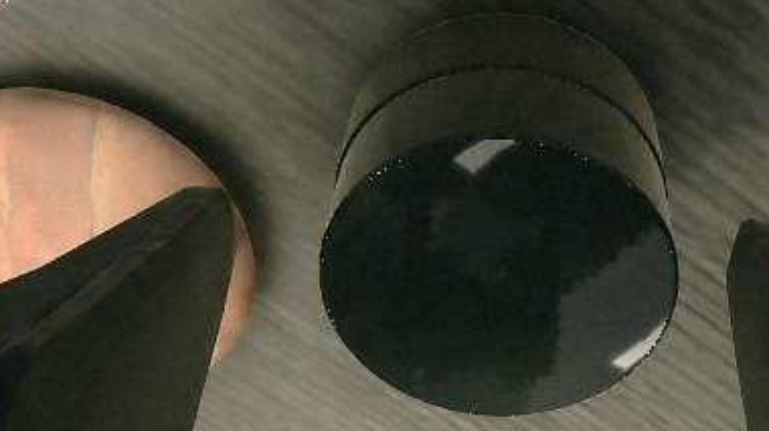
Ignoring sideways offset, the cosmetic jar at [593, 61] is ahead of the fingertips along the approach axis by 0.02 m.
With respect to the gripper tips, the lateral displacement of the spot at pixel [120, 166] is 0.05 m left.
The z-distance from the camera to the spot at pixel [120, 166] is 0.16 m.
